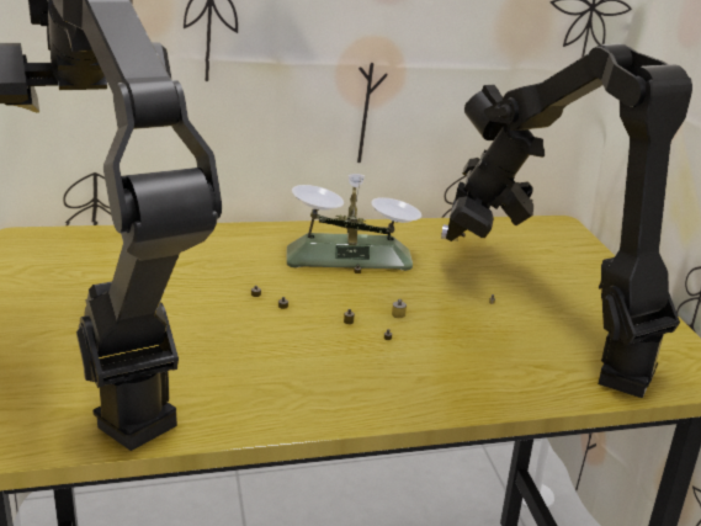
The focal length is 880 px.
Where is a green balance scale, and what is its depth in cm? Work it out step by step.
Location: (299, 253)
Endpoints: (349, 267), (351, 173)
Apparent size = sqrt((351 - 349)**2 + (267 - 173)**2) = 94 px
Physical size ~ 14.6 cm
Distance from the camera = focal length * physical size / apparent size = 880 * 14.6 / 94 = 136.7 cm
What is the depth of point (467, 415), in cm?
108.4
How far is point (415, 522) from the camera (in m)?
1.950
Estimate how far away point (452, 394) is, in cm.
112.0
